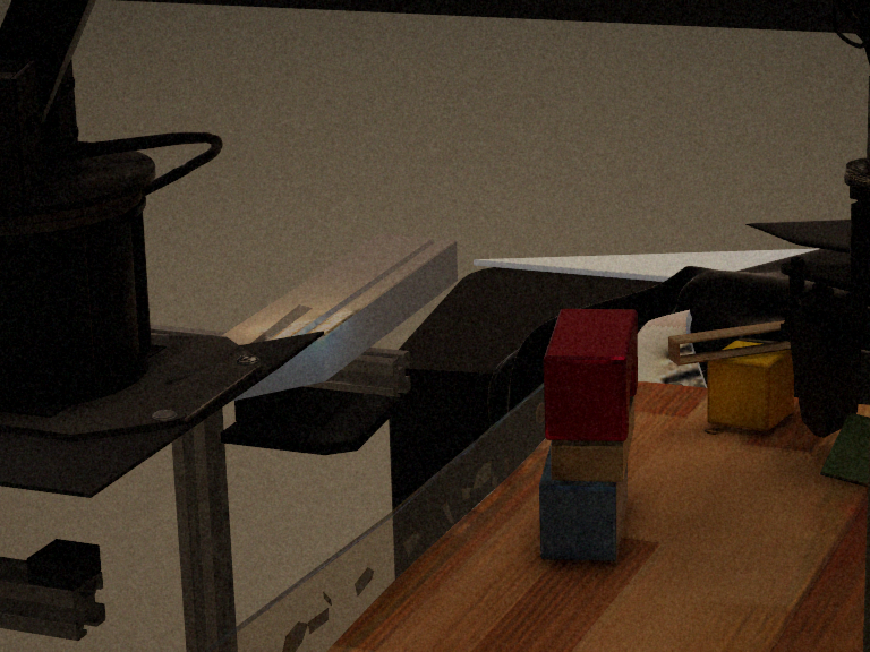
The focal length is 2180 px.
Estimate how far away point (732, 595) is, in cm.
74.7
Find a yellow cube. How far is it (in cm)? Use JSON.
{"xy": [767, 396], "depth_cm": 89.2}
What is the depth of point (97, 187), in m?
0.802
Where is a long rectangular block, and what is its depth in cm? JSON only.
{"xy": [726, 354], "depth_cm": 90.3}
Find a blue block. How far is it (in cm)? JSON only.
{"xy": [576, 512], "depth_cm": 76.8}
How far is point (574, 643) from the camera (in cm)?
71.3
